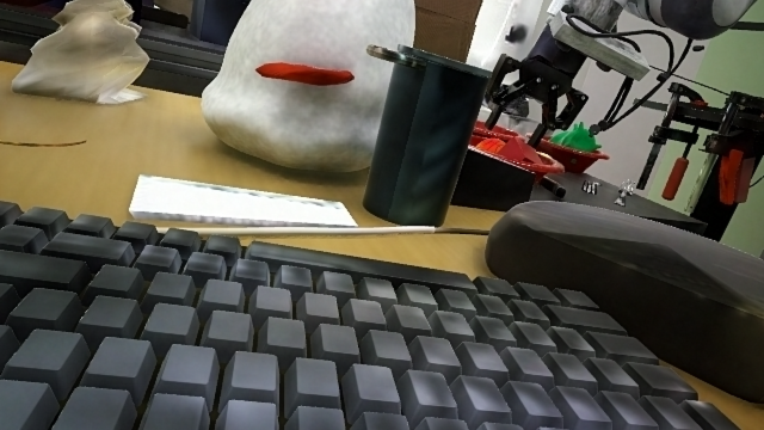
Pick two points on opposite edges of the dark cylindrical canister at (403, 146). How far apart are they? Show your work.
Physical size ≈ 12.4 cm
Edges: (382, 219), (431, 53)
Apparent size = √((431 - 382)² + (219 - 53)²) = 173 px
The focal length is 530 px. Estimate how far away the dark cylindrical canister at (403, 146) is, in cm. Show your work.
Depth = focal length · physical size / apparent size = 530 · 12.4 / 173 = 38.0 cm
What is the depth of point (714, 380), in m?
0.274
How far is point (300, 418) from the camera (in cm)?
14.4
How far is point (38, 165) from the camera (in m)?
0.339
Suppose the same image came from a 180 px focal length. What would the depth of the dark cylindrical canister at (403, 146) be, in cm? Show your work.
Depth = focal length · physical size / apparent size = 180 · 12.4 / 173 = 12.9 cm
